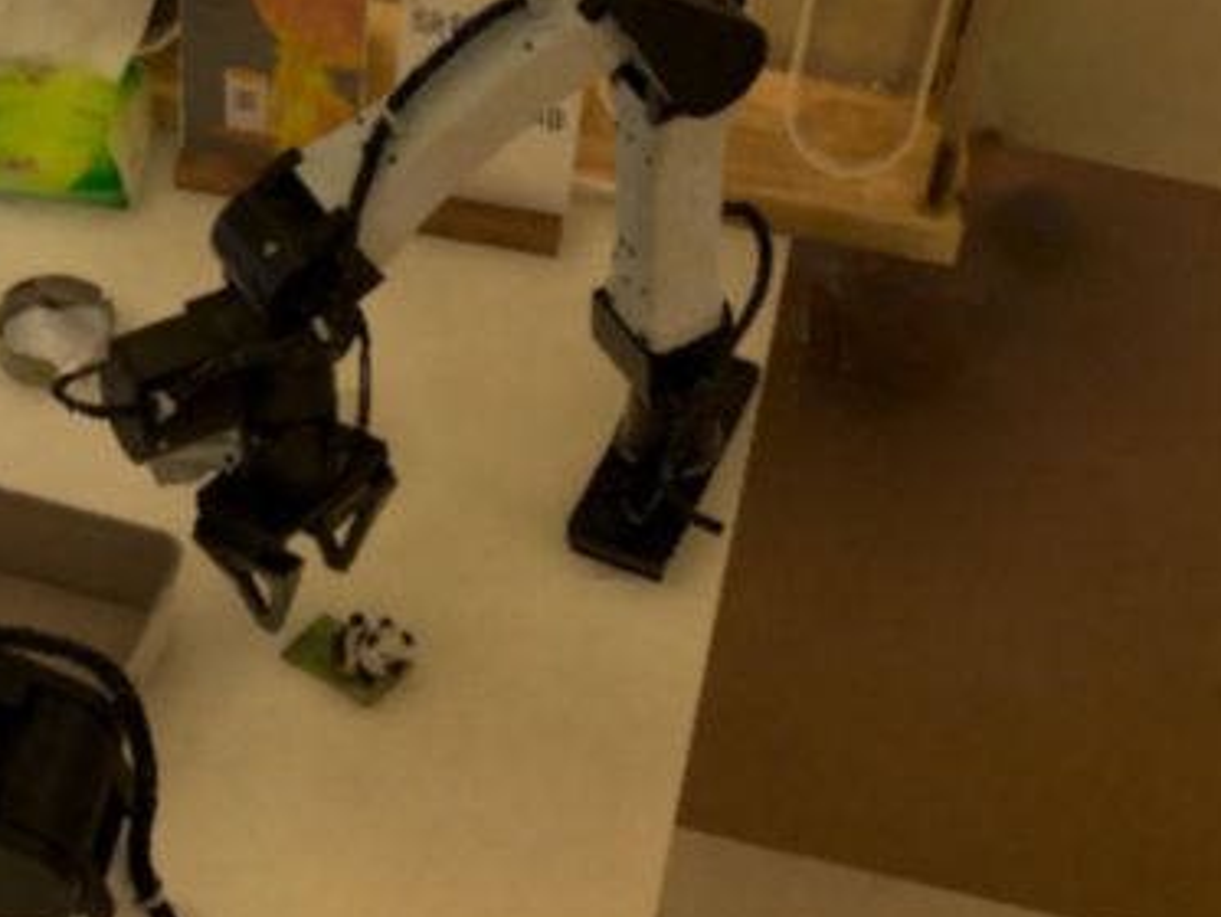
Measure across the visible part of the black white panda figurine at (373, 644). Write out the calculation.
Real size ~ 4.2 cm
Opposite edges: (350, 673), (392, 622)
Size in the image = sqrt((392 - 350)**2 + (673 - 622)**2) = 66 px
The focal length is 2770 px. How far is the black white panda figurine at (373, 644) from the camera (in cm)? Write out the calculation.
Depth = focal length * real size / size in the image = 2770 * 4.2 / 66 = 176.3 cm
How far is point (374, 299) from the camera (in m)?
1.914
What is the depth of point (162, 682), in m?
1.677
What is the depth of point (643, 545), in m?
1.752
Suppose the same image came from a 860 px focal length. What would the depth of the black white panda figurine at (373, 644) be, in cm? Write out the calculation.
Depth = focal length * real size / size in the image = 860 * 4.2 / 66 = 54.7 cm
